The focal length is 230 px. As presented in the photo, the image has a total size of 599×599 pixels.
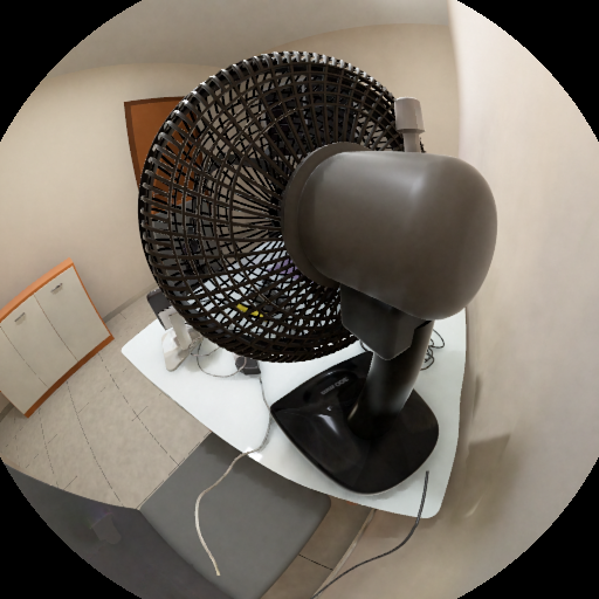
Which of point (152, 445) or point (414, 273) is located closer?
point (414, 273)

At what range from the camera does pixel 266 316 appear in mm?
196

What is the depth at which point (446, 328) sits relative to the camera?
0.50 metres

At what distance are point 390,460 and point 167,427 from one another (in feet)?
4.24

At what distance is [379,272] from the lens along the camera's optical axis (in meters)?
0.11

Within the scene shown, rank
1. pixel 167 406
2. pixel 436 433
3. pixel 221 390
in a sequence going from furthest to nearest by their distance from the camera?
pixel 167 406
pixel 221 390
pixel 436 433

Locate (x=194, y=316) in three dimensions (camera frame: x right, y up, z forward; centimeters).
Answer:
(-8.4, -1.4, 17.3)

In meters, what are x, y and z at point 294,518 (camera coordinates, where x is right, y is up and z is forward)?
(-0.013, -0.544, 0.396)

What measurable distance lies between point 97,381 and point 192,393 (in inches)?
66.57

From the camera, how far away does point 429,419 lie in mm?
292

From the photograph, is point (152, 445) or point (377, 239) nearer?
point (377, 239)

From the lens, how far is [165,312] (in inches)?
17.58

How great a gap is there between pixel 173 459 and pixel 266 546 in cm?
84.0

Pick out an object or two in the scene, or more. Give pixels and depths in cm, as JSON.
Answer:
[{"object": "black desk fan", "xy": [391, 233], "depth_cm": 9.5}, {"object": "phone", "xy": [158, 301], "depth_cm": 40.1}]

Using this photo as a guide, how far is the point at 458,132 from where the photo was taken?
1.38 metres

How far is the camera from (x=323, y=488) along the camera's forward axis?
0.851 ft

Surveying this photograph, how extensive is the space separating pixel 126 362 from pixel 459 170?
207.5cm

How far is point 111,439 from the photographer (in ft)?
3.02
